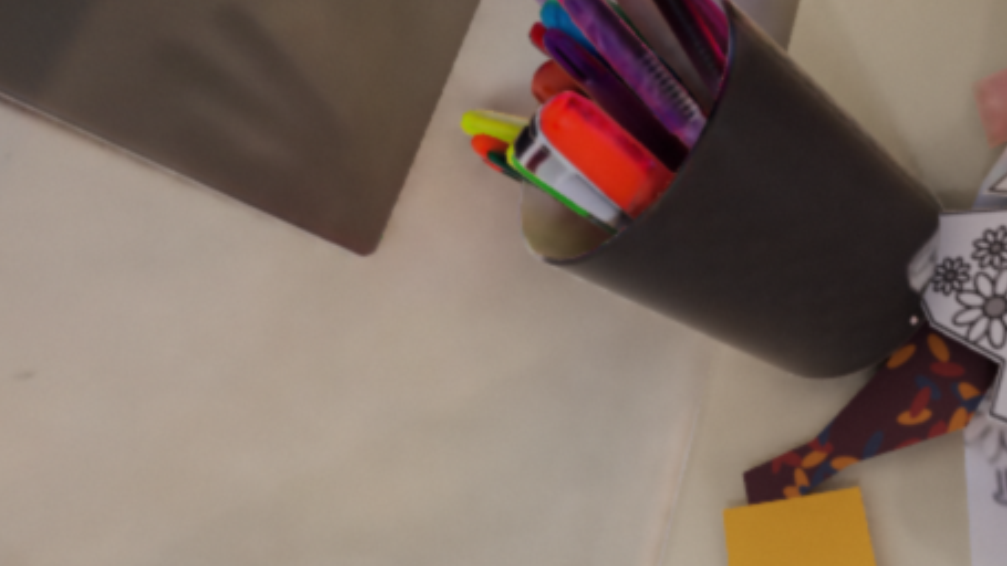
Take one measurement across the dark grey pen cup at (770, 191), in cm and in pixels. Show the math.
Physical size ≈ 7.5 cm
Edges: (668, 320), (841, 104)
Size in pixels = √((841 - 668)² + (320 - 104)²) = 277 px
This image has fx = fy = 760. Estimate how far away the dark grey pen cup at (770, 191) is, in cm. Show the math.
Distance = focal length · physical size / size in pixels = 760 · 7.5 / 277 = 20.6 cm
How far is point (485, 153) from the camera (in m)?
0.235
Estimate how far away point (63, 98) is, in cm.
19.0
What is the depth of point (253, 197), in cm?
21.2
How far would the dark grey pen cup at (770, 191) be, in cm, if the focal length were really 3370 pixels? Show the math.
Distance = focal length · physical size / size in pixels = 3370 · 7.5 / 277 = 91.2 cm
